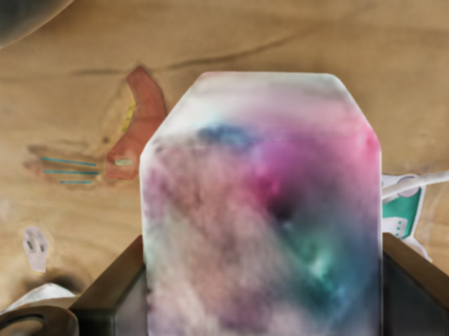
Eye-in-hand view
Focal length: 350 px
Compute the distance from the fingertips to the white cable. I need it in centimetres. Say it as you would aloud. seven centimetres
